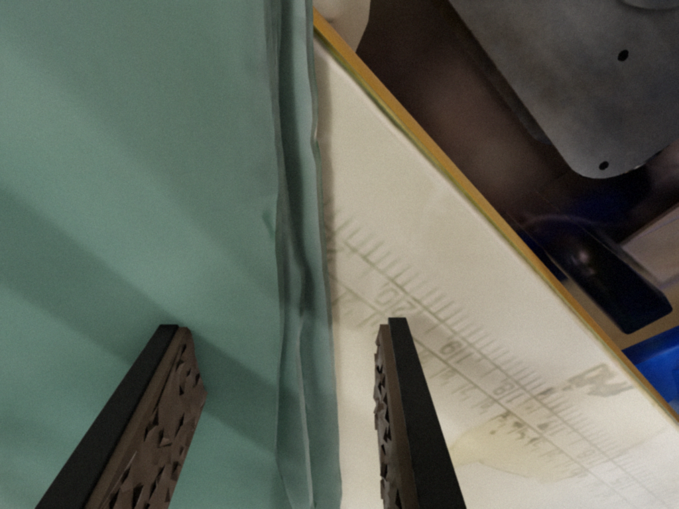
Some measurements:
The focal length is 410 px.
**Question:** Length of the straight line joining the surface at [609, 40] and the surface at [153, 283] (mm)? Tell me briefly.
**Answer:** About 586 millimetres, straight-line.

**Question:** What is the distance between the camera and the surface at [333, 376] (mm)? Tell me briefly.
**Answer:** Approximately 117 millimetres.

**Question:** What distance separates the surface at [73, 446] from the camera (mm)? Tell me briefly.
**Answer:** Looks like 118 millimetres.

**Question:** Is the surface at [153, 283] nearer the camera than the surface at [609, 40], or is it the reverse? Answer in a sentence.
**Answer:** That's the surface at [153, 283].

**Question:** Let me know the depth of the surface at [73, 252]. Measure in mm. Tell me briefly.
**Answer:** Around 81 millimetres.

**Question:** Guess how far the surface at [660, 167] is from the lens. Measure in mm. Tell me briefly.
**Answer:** 714 millimetres.

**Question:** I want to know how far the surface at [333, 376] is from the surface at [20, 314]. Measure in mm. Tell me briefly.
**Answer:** Best guess: 76 millimetres.

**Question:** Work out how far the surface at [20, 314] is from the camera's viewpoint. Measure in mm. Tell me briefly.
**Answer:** Somewhere near 90 millimetres.

